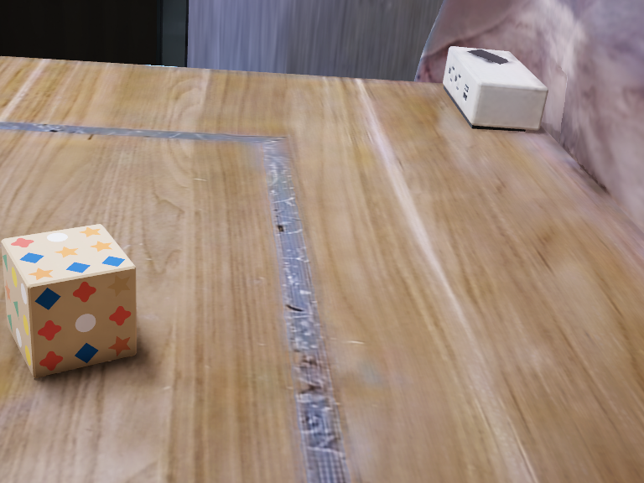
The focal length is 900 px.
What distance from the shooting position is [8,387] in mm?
462

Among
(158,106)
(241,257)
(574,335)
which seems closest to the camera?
(574,335)

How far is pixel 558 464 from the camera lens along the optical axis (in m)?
0.445

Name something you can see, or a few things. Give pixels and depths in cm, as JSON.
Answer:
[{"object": "toy block cube", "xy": [44, 292], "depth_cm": 45.1}, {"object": "white box", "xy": [498, 84], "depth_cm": 88.1}]

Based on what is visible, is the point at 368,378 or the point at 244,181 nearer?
the point at 368,378

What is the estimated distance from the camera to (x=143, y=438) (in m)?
0.435

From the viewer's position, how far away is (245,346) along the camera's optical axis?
515 millimetres

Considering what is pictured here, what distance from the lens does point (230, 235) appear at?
640 millimetres

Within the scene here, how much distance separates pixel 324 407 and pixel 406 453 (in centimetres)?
5.1

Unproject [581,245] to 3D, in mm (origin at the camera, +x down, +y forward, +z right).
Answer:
(3, 677, 194)

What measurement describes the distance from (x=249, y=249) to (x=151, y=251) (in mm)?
66

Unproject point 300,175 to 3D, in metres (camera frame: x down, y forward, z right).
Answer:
(-0.055, 0.751, -0.018)

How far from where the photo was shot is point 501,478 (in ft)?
1.418

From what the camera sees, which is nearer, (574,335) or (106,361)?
(106,361)

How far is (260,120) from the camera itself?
2.847 feet

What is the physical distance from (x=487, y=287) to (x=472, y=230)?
89 millimetres

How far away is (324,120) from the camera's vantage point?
884mm

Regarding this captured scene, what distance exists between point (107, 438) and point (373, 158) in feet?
1.420
